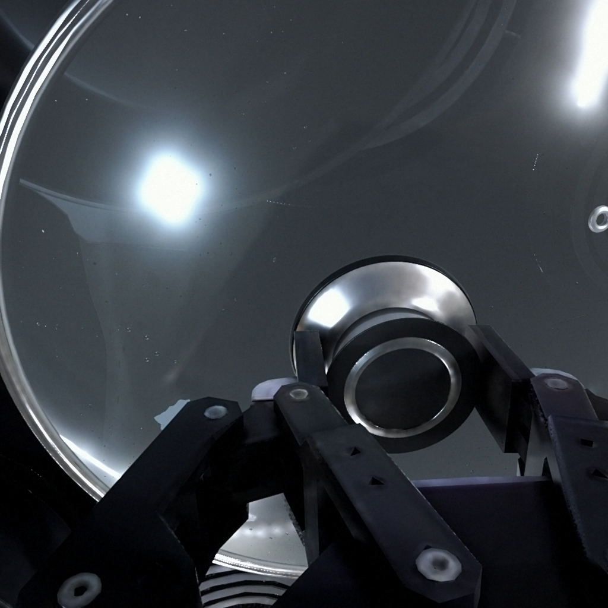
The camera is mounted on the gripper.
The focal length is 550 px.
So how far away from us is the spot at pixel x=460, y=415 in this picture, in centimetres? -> 16.2
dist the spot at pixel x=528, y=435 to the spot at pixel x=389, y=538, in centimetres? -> 7.0
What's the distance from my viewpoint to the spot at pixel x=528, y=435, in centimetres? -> 13.3
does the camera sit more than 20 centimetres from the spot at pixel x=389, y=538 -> No.
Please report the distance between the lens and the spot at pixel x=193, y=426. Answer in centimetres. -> 11.2
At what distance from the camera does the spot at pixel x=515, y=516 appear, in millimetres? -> 90
